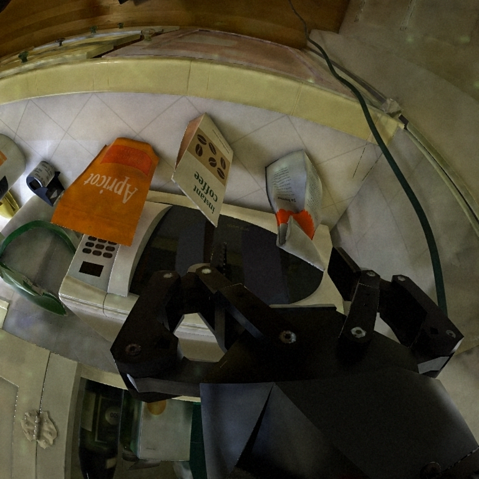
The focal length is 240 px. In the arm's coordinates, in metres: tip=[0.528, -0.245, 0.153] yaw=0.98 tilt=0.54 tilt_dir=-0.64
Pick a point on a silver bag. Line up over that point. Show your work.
Silver bag: pixel (288, 189)
Spot straight below the gripper: (266, 115)
Gap right in the picture ~ 0.039 m
Gap up in the picture ~ -0.087 m
Picture right, in the arm's axes = (cos(yaw), sin(yaw)) = (cos(0.98), sin(0.98)) = (0.557, 0.830)
Picture up, in the arm's axes = (-sin(yaw), cos(yaw)) = (-0.830, 0.557)
Move = gap right * picture right + gap up * picture up = 0.039 * (0.557, 0.830) + (-0.087) * (-0.830, 0.557) = (0.094, -0.016) m
New position = tip + move = (0.528, -0.245) + (0.094, -0.016) = (0.622, -0.261) m
Distance to move = sqrt(0.094**2 + (-0.016)**2) = 0.095 m
Lined up to begin with (within 0.02 m)? 0.095 >= 0.02, so no
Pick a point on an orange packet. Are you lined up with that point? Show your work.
Orange packet: pixel (115, 201)
Spot straight below the gripper: (266, 115)
Gap right in the picture ~ -0.207 m
Gap up in the picture ~ -0.072 m
Picture right, in the arm's axes = (cos(yaw), sin(yaw)) = (cos(0.98), sin(0.98)) = (0.557, 0.830)
Picture up, in the arm's axes = (-sin(yaw), cos(yaw)) = (-0.830, 0.557)
Move = gap right * picture right + gap up * picture up = -0.207 * (0.557, 0.830) + (-0.072) * (-0.830, 0.557) = (-0.056, -0.212) m
New position = tip + move = (0.528, -0.245) + (-0.056, -0.212) = (0.472, -0.457) m
Distance to move = sqrt((-0.056)**2 + (-0.212)**2) = 0.219 m
Lined up (within 0.02 m)? 0.219 >= 0.02, so no
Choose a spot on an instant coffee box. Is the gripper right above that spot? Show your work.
Instant coffee box: pixel (195, 168)
Spot straight below the gripper: (266, 115)
Gap right in the picture ~ -0.085 m
Gap up in the picture ~ -0.021 m
Picture right, in the arm's axes = (cos(yaw), sin(yaw)) = (cos(0.98), sin(0.98)) = (0.557, 0.830)
Picture up, in the arm's axes = (-sin(yaw), cos(yaw)) = (-0.830, 0.557)
Move = gap right * picture right + gap up * picture up = -0.085 * (0.557, 0.830) + (-0.021) * (-0.830, 0.557) = (-0.030, -0.082) m
New position = tip + move = (0.528, -0.245) + (-0.030, -0.082) = (0.498, -0.327) m
Distance to move = sqrt((-0.030)**2 + (-0.082)**2) = 0.087 m
Lined up (within 0.02 m)? 0.087 >= 0.02, so no
